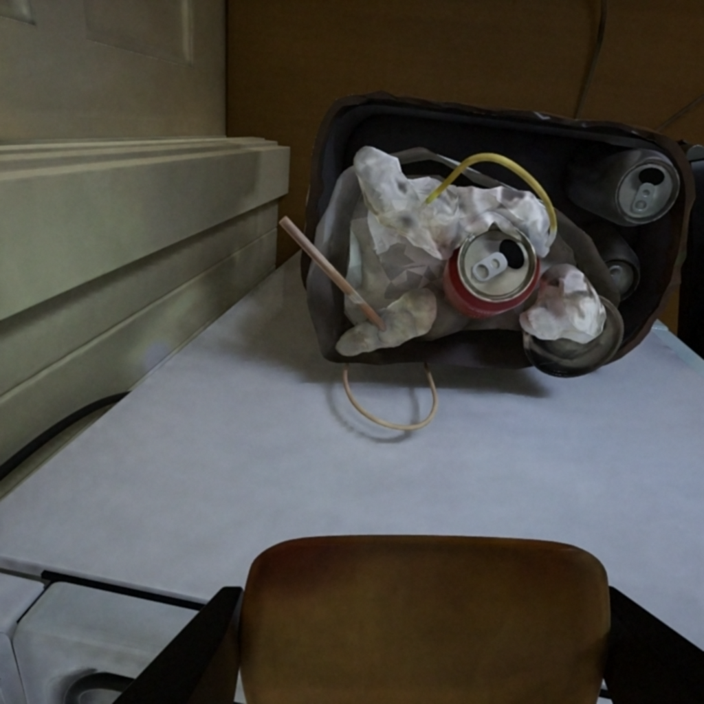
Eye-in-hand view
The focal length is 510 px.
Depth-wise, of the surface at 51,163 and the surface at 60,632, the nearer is the surface at 60,632.
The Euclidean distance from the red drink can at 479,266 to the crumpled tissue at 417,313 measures 62 mm.
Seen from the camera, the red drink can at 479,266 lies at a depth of 354 mm.
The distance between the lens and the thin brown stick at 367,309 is 394 mm.
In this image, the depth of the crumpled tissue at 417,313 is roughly 393 mm.
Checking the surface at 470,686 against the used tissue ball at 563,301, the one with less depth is the surface at 470,686.
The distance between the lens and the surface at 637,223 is 465 mm.
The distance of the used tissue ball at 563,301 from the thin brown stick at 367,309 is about 147 mm.
